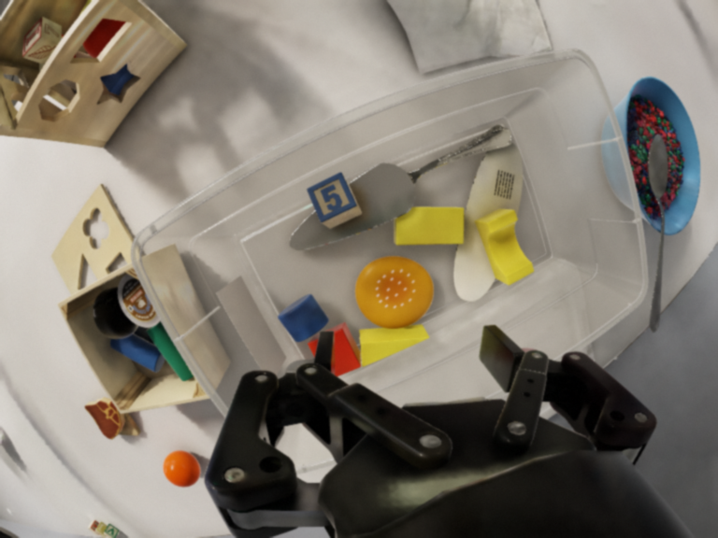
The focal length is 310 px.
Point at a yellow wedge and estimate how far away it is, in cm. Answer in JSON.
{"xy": [377, 345], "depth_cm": 26.0}
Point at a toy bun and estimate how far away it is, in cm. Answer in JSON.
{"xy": [392, 286], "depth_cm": 26.4}
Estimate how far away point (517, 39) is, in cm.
22.9
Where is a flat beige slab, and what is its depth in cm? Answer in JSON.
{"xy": [497, 174], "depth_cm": 25.9}
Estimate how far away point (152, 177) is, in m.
0.25
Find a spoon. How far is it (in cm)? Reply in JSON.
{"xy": [660, 177], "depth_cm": 22.0}
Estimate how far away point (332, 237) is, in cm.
25.7
